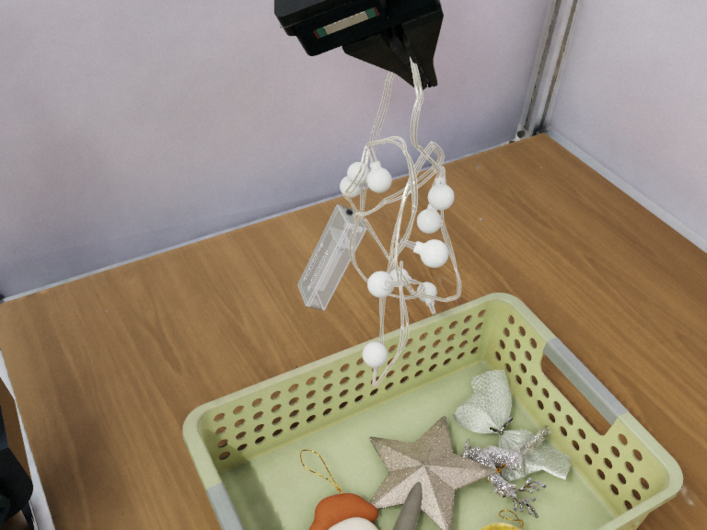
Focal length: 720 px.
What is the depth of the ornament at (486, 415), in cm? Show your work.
Physical span ≈ 4.5 cm
Edge pixels: (464, 427), (511, 404)
Apparent span = √((511 - 464)² + (427 - 404)²) = 52 px
Distance from the camera = focal length · physical span / apparent span = 720 · 4.5 / 52 = 62.3 cm
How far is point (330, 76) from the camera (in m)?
0.80
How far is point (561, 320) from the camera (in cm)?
71.3
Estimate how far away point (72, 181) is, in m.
0.72
